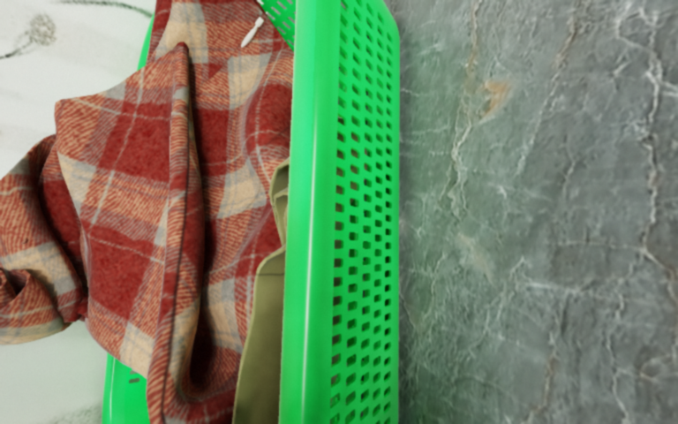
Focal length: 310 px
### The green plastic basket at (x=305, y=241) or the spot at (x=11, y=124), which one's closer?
The nearer one is the green plastic basket at (x=305, y=241).

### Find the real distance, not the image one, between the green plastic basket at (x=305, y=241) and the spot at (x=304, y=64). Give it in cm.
Roughly 5.4 cm in a straight line.

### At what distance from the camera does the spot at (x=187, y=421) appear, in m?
Looks like 0.124 m.

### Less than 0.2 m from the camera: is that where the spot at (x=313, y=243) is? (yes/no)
Yes

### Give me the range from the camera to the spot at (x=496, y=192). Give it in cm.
The depth is 14.8 cm.

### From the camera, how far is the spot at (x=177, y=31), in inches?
It's roughly 8.4 in from the lens.

